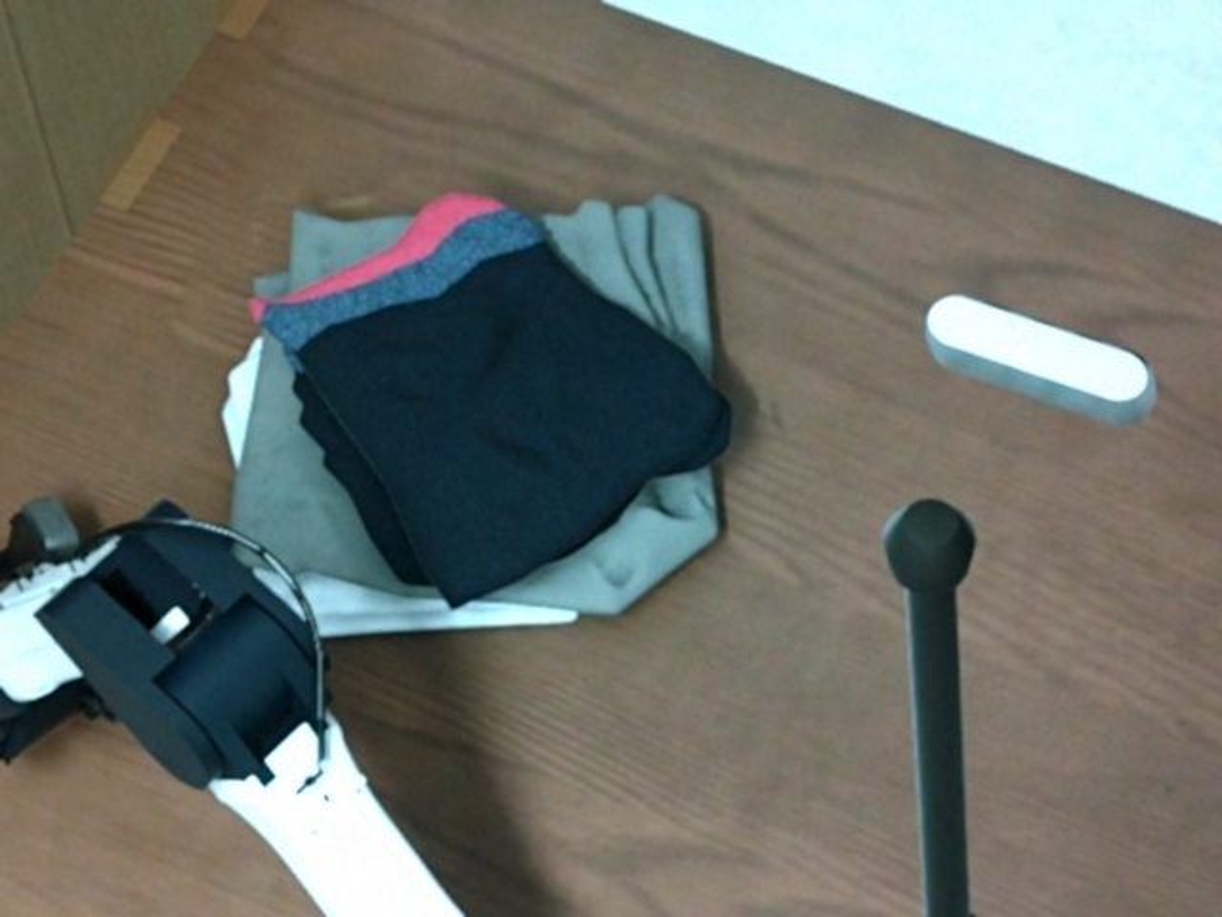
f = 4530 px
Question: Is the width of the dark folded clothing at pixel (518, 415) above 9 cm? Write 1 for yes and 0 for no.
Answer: 1

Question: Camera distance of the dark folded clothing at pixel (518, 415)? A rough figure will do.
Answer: 268 cm or so.

